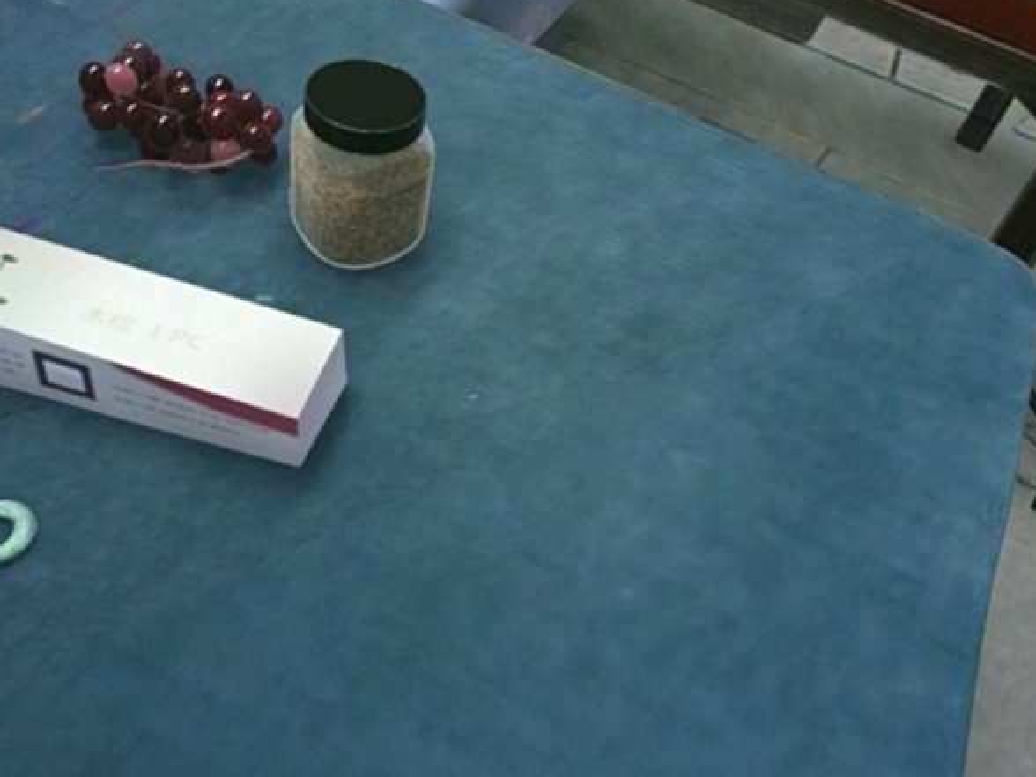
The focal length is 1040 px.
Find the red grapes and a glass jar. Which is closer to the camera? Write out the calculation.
Red grapes: at (143, 66), depth ≈ 63.1 cm
Glass jar: at (353, 196), depth ≈ 55.5 cm
Compare the depths: 55.5 < 63.1
Closer: glass jar
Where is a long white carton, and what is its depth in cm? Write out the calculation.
Pixel: (245, 356)
Edge pixels: (104, 413), (145, 271)
Apparent size = √((145 − 104)² + (413 − 271)²) = 148 px
Physical size ≈ 7.2 cm
Distance from the camera = focal length × physical size ÷ apparent size = 1040 × 7.2 ÷ 148 = 50.6 cm
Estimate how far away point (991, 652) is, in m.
1.40
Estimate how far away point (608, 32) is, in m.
2.26
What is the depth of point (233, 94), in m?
0.63
